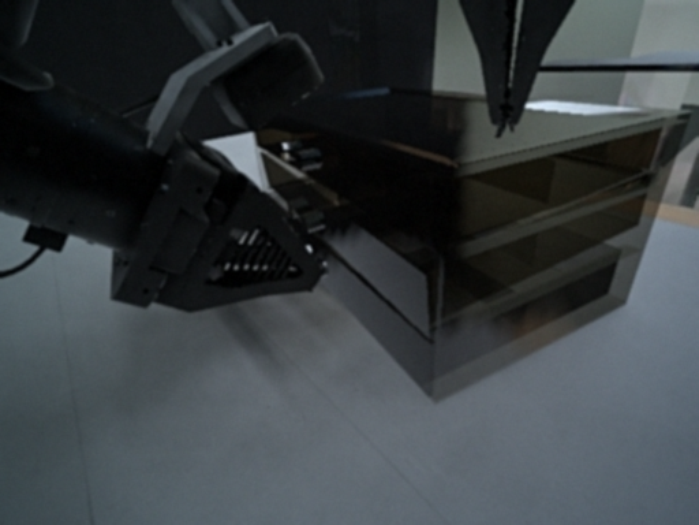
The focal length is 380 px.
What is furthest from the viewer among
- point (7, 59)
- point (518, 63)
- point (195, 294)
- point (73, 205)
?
point (195, 294)

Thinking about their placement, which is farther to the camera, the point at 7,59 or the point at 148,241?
the point at 148,241

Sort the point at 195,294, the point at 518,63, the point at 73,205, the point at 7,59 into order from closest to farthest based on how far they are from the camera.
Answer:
1. the point at 7,59
2. the point at 518,63
3. the point at 73,205
4. the point at 195,294

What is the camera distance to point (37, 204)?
143 millimetres

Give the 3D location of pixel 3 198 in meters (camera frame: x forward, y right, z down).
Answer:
(0.140, -0.126, -0.023)

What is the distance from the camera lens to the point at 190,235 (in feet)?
0.50

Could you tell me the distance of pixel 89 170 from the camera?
0.14 meters

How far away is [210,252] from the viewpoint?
16.7 cm

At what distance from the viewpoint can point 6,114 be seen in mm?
130

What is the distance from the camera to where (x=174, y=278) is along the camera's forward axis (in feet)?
0.54

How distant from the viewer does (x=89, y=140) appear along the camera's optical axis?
14.5 centimetres

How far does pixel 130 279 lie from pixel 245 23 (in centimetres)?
12.3

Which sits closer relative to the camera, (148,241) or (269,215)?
(148,241)

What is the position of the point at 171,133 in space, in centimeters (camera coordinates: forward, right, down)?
(15.2, -7.0, -5.1)

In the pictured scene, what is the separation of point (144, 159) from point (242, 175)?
3.9cm

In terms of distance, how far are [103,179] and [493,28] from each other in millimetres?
148

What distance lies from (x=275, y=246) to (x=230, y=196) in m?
0.04

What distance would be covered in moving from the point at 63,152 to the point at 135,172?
24 mm

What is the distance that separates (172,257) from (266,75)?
83 mm

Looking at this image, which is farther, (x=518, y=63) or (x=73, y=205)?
(x=73, y=205)

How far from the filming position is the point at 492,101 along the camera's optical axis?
14.2 centimetres

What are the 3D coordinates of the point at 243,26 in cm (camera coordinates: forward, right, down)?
(17.4, -4.8, -10.6)

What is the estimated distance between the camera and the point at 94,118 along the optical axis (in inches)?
5.89
